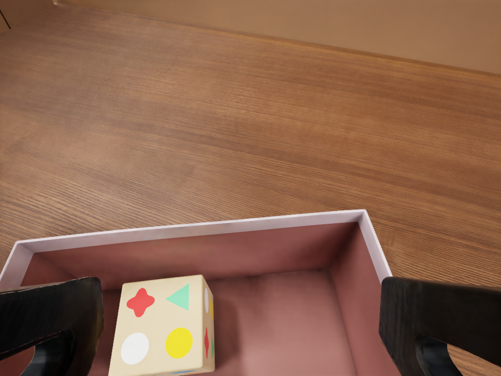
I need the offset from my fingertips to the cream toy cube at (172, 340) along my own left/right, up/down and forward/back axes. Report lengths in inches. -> Left 1.6 in; down 2.6 in; forward 3.0 in.
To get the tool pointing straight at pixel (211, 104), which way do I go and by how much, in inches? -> Left 1.9 in; up 3.8 in.
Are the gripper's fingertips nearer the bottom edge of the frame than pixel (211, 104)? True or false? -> True.
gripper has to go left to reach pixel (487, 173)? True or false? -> False.
